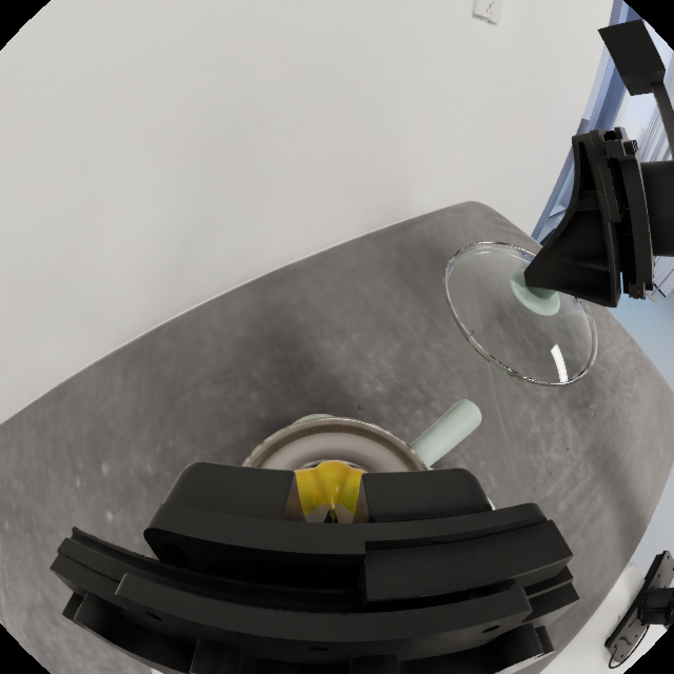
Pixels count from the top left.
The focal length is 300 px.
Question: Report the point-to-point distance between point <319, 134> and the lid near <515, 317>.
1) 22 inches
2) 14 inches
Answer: 2) 14 inches

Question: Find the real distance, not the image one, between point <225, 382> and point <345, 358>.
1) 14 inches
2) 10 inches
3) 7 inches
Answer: 3) 7 inches

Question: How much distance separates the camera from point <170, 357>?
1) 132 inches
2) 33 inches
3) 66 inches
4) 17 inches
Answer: 4) 17 inches

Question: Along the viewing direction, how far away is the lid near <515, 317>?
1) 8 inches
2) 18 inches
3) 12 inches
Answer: 1) 8 inches

